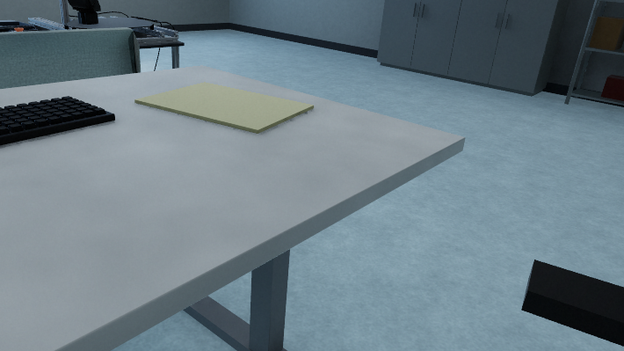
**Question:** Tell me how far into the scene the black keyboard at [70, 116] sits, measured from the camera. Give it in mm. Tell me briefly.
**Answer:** About 743 millimeters.

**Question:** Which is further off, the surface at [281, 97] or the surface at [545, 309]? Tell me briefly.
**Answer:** That's the surface at [281, 97].

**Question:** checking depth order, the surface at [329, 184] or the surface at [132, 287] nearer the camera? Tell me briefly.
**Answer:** The surface at [132, 287] is nearer.

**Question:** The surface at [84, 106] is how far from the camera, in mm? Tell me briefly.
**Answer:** Somewhere near 798 millimeters.

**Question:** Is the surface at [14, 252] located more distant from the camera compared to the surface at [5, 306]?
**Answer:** Yes.

